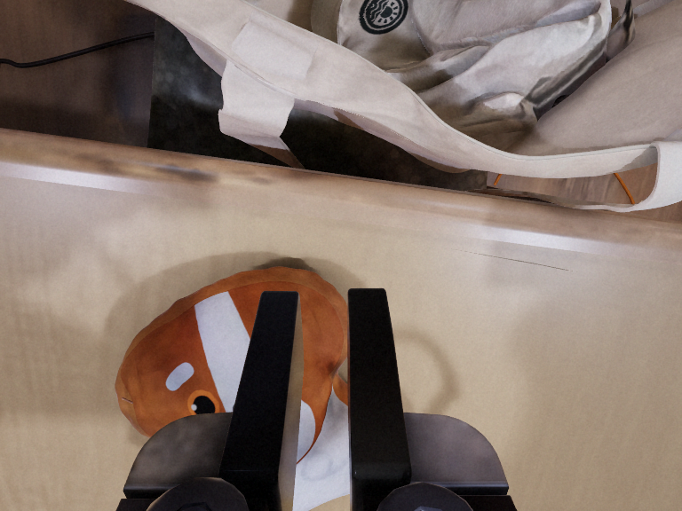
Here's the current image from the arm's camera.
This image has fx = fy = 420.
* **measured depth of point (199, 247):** 21.0 cm
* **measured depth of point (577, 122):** 23.2 cm
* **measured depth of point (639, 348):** 22.9 cm
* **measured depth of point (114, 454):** 24.0 cm
